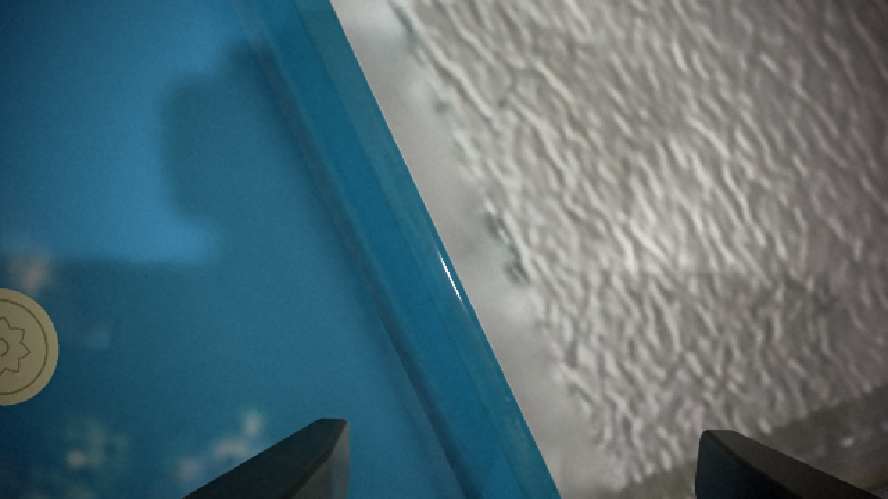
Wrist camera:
**Question:** sideways + vertical offset from gripper axis to pixel <136, 106>
**Answer:** Needs 8.1 cm to the left and 4.6 cm up to point at pixel <136, 106>.

**Question:** Give me the side offset to pixel <95, 186>, measured from the fingertips.
**Answer:** 9.1 cm to the left to line up with pixel <95, 186>.

**Question:** In gripper-forward terms, how far away is pixel <136, 106> from the tips?
**Answer:** 7.3 cm ahead.

**Question:** How far forward until the jaws are level with pixel <95, 186>?
**Answer:** About 7.0 cm along the axis.

**Question:** How far is pixel <255, 430> displaced sideways from the gripper fingers?
**Answer:** Best guess: 5.5 cm to the left.

**Question:** Please estimate how far pixel <255, 430> lies ahead of the gripper tips along its pointing axis.
**Answer:** Around 6.0 cm forward.

